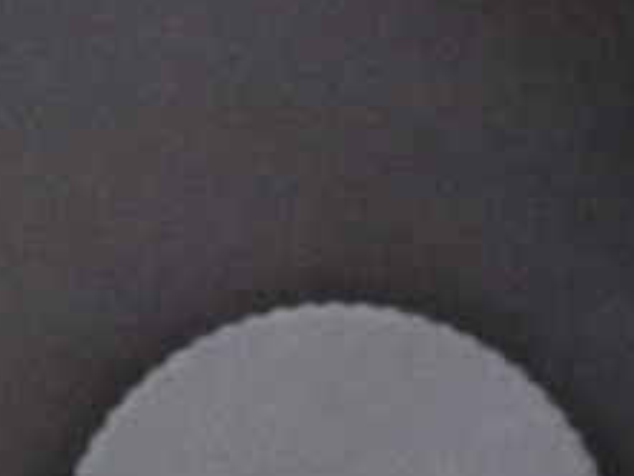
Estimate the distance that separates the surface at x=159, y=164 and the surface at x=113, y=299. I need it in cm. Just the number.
1.4
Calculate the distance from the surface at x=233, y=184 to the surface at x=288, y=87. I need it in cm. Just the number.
1.1
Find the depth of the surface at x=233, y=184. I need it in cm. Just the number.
19.3
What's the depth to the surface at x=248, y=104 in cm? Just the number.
19.6
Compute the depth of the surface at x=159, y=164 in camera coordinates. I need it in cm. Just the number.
19.4
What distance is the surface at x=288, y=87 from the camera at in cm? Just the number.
19.7
